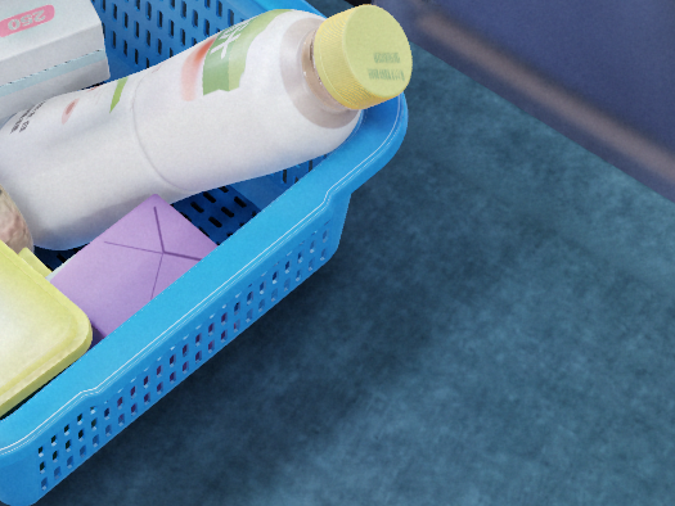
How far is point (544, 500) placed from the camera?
6.839 feet

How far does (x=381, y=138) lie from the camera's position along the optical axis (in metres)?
2.069

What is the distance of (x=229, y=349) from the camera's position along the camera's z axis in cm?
214.8

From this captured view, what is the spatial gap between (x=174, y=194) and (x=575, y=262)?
182 millimetres

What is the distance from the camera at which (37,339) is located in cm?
206.2

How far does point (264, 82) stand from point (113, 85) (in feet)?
0.345

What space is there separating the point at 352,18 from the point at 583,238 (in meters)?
0.191

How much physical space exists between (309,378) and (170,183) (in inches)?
4.28

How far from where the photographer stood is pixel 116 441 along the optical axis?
2.127 metres

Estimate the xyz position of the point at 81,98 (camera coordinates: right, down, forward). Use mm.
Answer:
(-112, -68, 2133)

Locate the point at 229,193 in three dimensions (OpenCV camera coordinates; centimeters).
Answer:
(-4.8, -2.7, 219.3)

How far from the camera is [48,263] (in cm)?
218.2

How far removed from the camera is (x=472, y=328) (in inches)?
84.25

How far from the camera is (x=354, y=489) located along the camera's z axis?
2099mm

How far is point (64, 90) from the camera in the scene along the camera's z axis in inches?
85.30

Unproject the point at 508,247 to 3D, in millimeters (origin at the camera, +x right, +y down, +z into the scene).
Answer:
(75, -3, 2163)
